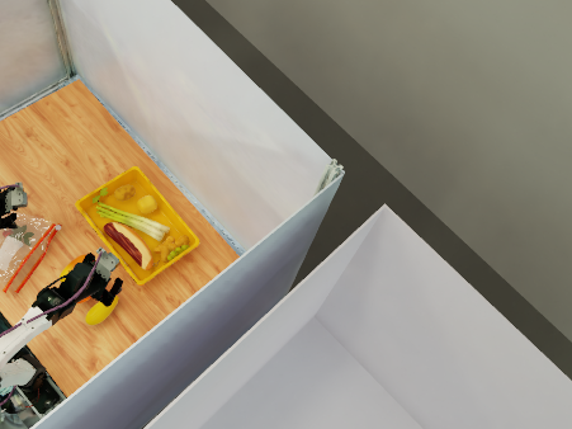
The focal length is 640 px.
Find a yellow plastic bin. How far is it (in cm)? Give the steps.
Pixel: (143, 189)
Endpoints: (105, 182), (170, 265)
Size in pixels = √((170 - 105)² + (265 - 182)²) = 105 px
Actual size ≈ 37.2 cm
Distance from the camera = focal length × actual size / size in pixels = 640 × 37.2 / 105 = 226.7 cm
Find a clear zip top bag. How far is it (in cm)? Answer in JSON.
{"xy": [5, 250], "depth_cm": 205.0}
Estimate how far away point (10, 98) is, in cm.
240.2
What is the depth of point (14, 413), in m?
1.932
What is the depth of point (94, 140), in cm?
239.4
